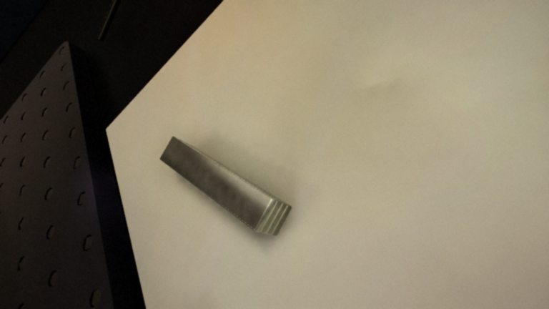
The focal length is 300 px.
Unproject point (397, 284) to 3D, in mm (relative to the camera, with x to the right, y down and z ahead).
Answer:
(28, 29, 69)

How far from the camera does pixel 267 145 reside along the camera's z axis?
102mm

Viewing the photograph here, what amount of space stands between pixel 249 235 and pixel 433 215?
0.169 ft

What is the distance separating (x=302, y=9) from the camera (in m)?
0.116

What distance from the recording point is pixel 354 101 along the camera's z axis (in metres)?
0.091

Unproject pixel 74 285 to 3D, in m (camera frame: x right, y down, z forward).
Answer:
(-0.082, 0.054, 0.125)

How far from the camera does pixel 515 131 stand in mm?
67

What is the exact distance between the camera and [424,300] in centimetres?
6.5

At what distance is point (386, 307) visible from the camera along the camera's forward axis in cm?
6.8

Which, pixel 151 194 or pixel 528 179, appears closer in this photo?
pixel 528 179

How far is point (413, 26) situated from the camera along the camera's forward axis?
0.292 feet

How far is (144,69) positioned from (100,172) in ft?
0.224

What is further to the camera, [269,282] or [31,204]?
[31,204]

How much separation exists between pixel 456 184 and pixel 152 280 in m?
0.101

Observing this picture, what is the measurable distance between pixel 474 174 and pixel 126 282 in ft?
0.407

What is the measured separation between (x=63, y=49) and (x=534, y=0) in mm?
277

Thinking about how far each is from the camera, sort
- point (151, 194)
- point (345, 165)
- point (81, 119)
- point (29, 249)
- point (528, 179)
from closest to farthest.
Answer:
point (528, 179) < point (345, 165) < point (151, 194) < point (29, 249) < point (81, 119)

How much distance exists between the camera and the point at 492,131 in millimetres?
69

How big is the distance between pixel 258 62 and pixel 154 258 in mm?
84

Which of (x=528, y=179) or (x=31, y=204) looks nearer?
(x=528, y=179)

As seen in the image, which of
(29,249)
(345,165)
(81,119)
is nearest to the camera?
(345,165)

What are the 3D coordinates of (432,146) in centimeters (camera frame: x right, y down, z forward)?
(3.9, -0.2, 7.5)

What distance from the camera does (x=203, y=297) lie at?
0.311 ft
